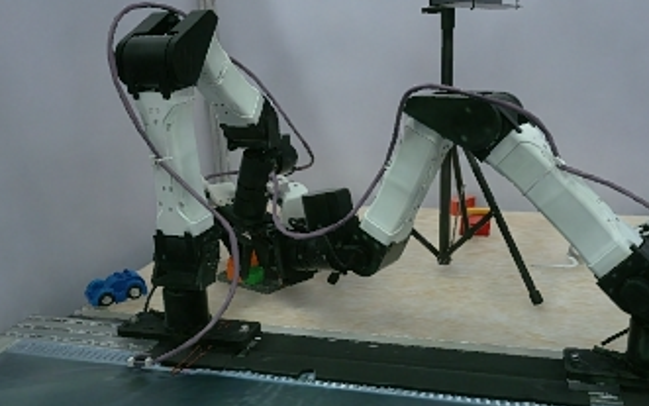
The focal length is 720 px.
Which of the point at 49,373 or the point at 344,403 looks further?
the point at 49,373

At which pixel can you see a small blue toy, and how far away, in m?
[134,281], 1.194 m

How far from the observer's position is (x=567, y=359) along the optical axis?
859mm

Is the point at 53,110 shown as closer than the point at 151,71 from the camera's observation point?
No

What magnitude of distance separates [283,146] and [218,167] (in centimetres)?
60.2

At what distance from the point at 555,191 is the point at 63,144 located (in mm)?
820

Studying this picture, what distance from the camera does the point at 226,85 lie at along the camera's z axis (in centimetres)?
102.9

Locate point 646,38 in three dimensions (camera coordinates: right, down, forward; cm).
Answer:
(64.8, -33.1, 146.3)

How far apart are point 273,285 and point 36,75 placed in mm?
512

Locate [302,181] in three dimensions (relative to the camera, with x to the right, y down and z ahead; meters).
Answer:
(-0.053, -0.052, 1.764)

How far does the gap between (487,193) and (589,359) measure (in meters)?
0.354

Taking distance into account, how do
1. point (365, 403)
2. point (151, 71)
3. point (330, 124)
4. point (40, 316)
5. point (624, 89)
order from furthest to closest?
point (330, 124), point (624, 89), point (40, 316), point (151, 71), point (365, 403)

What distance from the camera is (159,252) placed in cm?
98.4

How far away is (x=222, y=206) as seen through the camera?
3.926ft

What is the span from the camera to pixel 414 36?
1598 millimetres

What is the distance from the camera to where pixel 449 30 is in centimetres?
114.9

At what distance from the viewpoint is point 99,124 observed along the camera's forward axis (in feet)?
4.359

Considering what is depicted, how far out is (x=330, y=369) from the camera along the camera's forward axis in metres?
0.911
